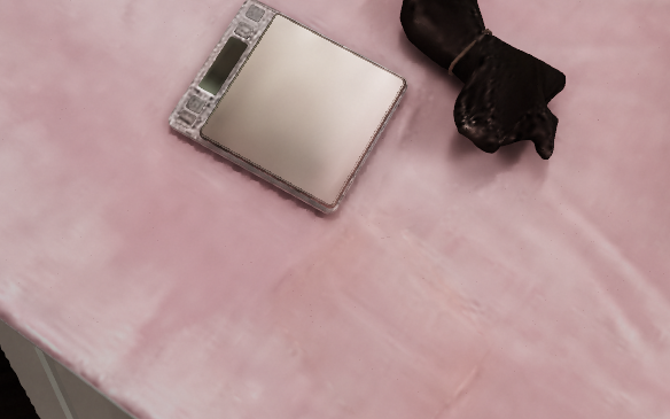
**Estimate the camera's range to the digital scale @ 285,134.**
Maybe 43.2 cm.

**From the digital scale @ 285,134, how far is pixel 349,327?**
I get 13.0 cm.

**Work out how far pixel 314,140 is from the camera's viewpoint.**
The camera is 43.1 cm from pixel 314,140.

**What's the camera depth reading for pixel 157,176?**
The camera is 44.8 cm from pixel 157,176.

